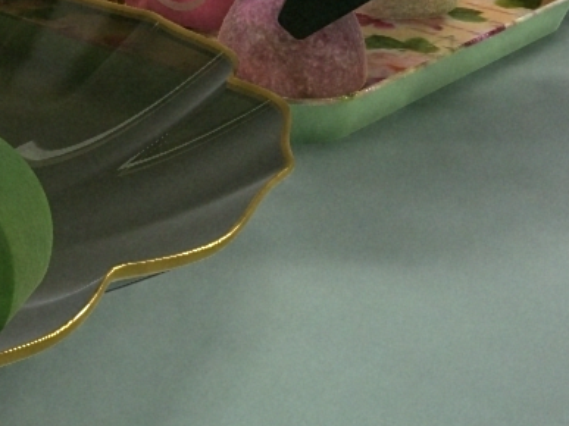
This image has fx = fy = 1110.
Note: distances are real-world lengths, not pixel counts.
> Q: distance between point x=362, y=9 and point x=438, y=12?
33 mm
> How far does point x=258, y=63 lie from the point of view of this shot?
379 mm
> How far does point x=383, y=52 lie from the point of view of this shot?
439 mm
